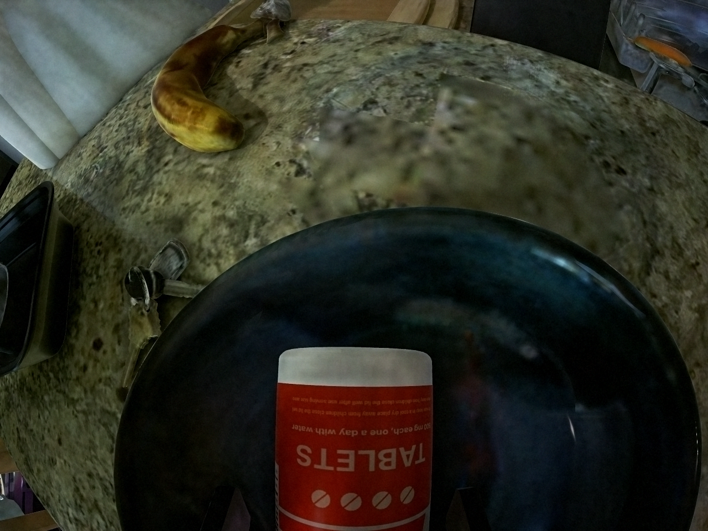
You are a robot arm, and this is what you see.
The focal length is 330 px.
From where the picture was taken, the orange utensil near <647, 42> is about 21.9 centimeters away.
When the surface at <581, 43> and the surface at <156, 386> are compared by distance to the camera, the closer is the surface at <156, 386>.
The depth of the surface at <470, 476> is 10.6 centimeters.
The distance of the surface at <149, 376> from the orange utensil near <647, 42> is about 53.8 centimeters.
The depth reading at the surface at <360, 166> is 17.7 centimeters.
